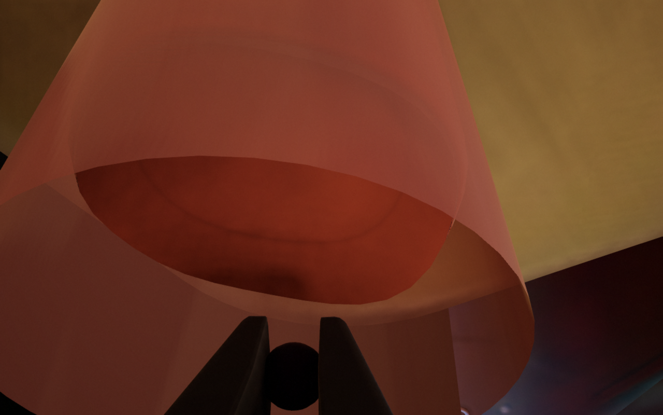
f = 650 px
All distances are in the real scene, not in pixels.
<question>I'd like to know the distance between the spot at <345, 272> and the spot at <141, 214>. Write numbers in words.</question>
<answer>Thirty-five millimetres.</answer>
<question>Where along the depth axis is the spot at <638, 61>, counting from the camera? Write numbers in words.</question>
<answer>One hundred twenty-one millimetres.</answer>
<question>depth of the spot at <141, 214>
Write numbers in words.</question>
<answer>One hundred five millimetres.</answer>
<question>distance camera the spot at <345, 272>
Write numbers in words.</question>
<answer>One hundred eleven millimetres.</answer>
